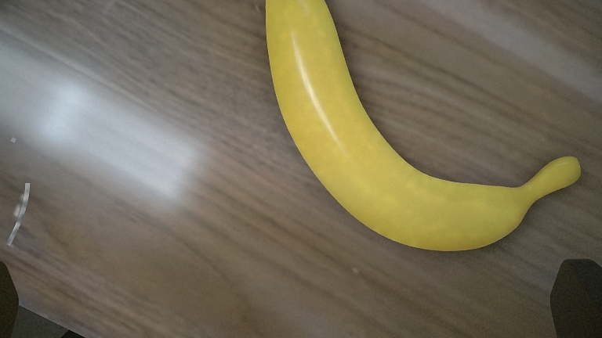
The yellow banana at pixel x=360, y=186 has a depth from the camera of 26.8 cm.
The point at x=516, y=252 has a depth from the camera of 30.7 cm.
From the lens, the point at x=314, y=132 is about 26.7 cm away.
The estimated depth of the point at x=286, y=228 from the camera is 29.8 cm.
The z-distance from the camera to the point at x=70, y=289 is 29.1 cm.
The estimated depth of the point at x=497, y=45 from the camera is 30.5 cm.
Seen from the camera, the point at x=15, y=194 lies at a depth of 28.8 cm.
